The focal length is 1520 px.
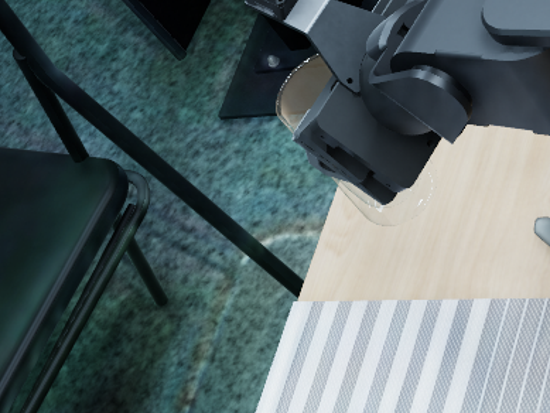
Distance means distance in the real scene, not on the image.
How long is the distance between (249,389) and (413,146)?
1.226 metres

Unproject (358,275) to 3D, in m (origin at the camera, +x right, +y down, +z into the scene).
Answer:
(0.055, 0.045, 1.002)

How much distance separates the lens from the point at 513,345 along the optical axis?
2.939 feet

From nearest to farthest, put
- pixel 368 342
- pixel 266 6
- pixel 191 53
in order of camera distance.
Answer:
pixel 266 6 → pixel 368 342 → pixel 191 53

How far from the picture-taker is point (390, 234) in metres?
1.008

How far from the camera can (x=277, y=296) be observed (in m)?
2.093

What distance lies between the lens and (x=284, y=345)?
0.997 m

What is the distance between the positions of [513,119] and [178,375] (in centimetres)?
142.2

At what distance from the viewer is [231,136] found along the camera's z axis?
2353 mm

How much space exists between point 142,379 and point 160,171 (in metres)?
0.479

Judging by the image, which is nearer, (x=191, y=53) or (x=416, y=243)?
(x=416, y=243)

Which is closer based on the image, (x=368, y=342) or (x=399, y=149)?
(x=399, y=149)

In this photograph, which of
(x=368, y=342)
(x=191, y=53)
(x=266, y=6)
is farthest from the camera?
(x=191, y=53)

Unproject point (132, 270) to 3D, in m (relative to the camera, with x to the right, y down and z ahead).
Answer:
(-0.214, 0.097, 2.293)

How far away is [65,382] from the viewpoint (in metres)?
2.227

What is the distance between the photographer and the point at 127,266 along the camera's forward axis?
2.304 metres

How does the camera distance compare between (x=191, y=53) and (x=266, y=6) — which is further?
(x=191, y=53)

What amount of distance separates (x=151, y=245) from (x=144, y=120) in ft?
0.918

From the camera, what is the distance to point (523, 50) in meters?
0.689

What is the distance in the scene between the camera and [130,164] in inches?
96.43

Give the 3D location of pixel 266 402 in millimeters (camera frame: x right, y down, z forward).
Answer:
(-5, 126, 977)

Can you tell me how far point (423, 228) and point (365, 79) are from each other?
0.202m
